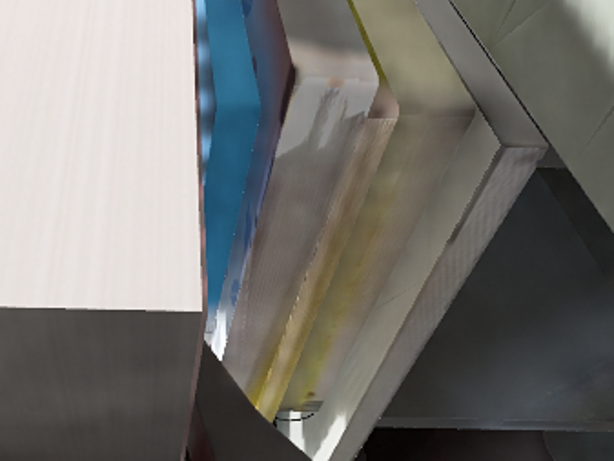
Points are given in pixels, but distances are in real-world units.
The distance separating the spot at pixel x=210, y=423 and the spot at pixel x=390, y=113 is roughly 137 millimeters.
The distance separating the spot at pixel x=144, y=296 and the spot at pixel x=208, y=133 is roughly 191 millimeters.
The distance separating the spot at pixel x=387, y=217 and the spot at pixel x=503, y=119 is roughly 53 millimeters.
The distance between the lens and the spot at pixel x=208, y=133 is 227 millimeters.
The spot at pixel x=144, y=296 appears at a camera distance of 41 millimeters.
